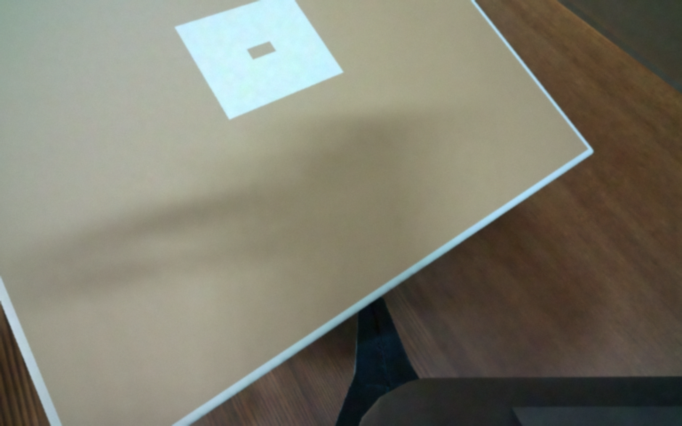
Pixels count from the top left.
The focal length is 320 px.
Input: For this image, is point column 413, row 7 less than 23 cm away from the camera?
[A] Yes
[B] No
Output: A
